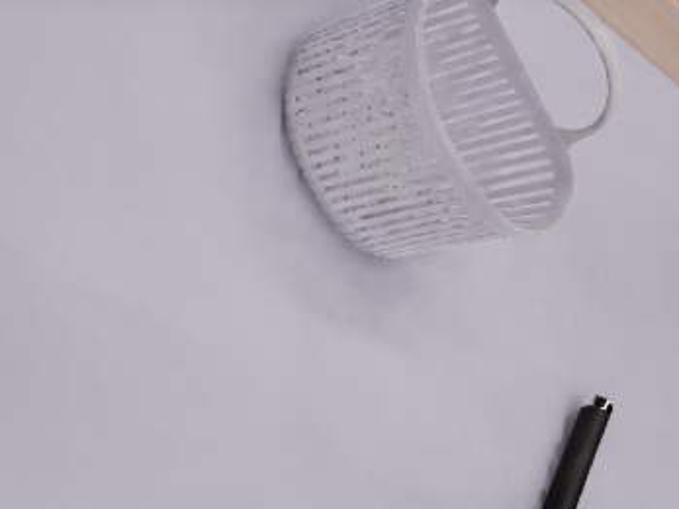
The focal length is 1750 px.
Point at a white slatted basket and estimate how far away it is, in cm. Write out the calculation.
Position in the image: (331, 190)
Opposite edges: (290, 129), (598, 129)
Span in pixels = 598 - 290 = 308 px
Actual span ≈ 15.9 cm
Distance from the camera = focal length * actual span / span in pixels = 1750 * 15.9 / 308 = 90.3 cm
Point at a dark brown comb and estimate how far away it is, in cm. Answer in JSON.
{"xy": [593, 431], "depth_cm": 103.6}
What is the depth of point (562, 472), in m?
1.021
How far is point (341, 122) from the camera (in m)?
0.856
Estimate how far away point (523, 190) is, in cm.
93.5
